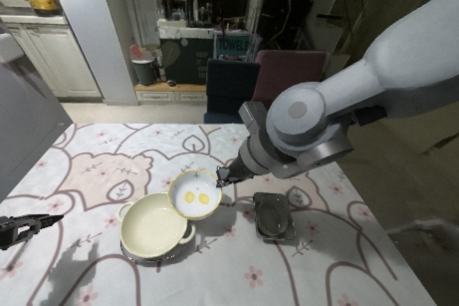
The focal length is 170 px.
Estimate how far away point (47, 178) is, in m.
0.59
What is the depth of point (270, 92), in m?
1.94
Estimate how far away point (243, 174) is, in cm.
32.7
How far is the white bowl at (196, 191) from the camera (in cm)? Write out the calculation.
True size: about 14.0 cm
Opposite edges: (178, 214), (211, 174)
Size in pixels = sqrt((211 - 178)^2 + (214 - 174)^2) = 52 px
Depth = focal length * true size / size in pixels = 170 * 14.0 / 52 = 45.8 cm
